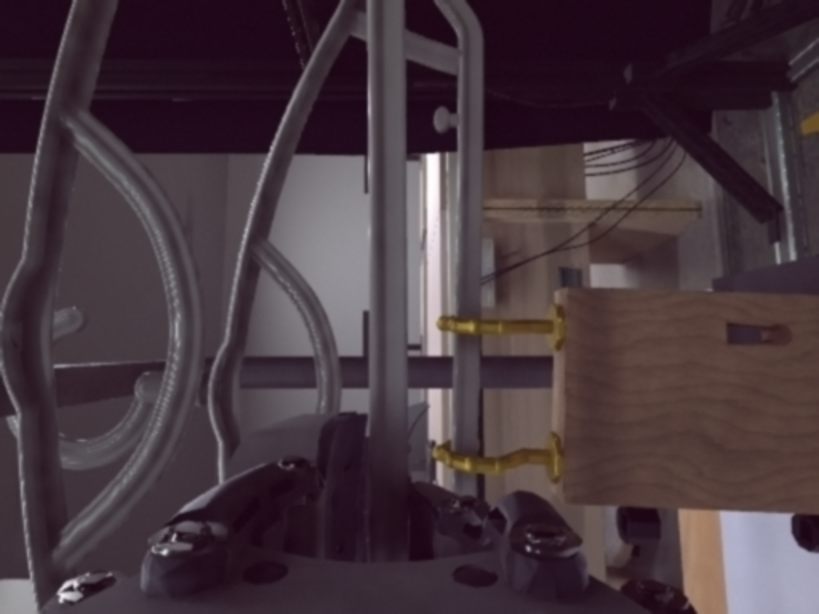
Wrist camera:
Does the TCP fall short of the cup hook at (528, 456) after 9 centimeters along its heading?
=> No
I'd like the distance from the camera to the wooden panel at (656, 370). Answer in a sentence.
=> It's 20.0 centimeters away.
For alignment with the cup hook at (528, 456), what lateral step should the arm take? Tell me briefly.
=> For the cup hook at (528, 456): 5.2 centimeters to the right.
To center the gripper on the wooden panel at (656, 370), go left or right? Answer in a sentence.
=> I'd say right.
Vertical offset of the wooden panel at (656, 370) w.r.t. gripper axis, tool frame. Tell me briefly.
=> Around 3.3 centimeters up, I think.
